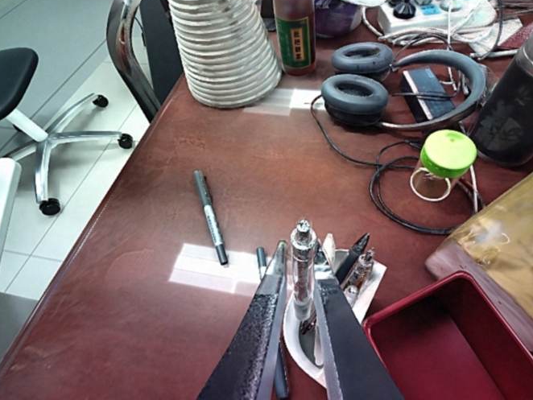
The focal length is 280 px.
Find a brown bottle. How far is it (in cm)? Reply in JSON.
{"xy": [300, 30], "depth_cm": 42.2}
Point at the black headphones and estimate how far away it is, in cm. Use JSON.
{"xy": [361, 93], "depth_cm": 40.8}
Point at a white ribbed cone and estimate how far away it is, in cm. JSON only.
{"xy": [233, 47], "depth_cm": 39.4}
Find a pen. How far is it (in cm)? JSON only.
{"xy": [303, 233], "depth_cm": 9.6}
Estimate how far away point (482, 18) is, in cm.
48.9
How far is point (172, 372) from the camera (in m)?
0.27
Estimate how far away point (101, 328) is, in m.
0.29
